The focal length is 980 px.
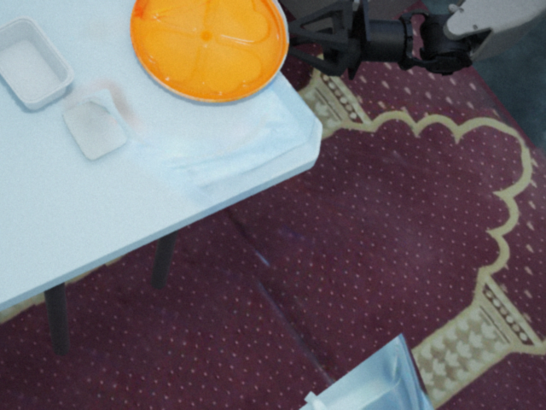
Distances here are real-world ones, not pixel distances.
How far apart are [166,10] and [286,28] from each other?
0.519 feet

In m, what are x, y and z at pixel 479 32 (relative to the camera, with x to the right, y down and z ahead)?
(0.276, -0.230, 1.314)

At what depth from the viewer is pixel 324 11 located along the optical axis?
1282 millimetres

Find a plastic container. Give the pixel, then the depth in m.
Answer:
(42,75), 1.234 m

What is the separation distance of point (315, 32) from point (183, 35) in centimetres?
17.0

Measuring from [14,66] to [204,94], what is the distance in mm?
238

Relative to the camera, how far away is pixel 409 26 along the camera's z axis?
4.278 feet

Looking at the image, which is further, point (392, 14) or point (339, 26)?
point (392, 14)

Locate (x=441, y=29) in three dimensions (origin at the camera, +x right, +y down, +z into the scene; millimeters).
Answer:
(226, -235, 1317)

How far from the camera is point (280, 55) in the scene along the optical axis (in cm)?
128.6

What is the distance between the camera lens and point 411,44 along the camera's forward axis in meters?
1.30

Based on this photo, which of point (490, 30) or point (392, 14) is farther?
point (392, 14)

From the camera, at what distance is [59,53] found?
47.53 inches

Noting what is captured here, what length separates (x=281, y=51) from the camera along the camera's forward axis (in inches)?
50.76

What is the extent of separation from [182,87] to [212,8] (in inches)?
4.96

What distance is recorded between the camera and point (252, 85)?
1.26 m

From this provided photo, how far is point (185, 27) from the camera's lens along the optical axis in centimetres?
128.2

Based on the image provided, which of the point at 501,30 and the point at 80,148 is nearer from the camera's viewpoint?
the point at 80,148

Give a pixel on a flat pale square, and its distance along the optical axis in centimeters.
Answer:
(102, 134), 121.1 centimeters
